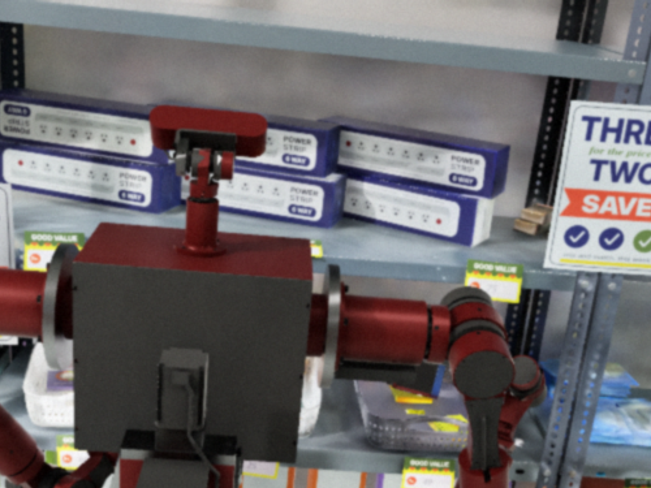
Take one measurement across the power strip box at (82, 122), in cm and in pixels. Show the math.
Real span ≈ 10.9 cm
Edge pixels: (78, 151), (86, 97)
Apparent span = √((86 − 78)² + (151 − 97)²) = 55 px
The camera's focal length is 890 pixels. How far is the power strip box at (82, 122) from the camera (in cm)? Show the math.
Depth = focal length × real span ÷ apparent span = 890 × 10.9 ÷ 55 = 176.4 cm
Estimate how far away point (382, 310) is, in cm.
122.5
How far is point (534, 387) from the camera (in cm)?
150.7
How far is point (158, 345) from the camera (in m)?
1.157
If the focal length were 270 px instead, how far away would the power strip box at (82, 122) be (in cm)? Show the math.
Depth = focal length × real span ÷ apparent span = 270 × 10.9 ÷ 55 = 53.5 cm
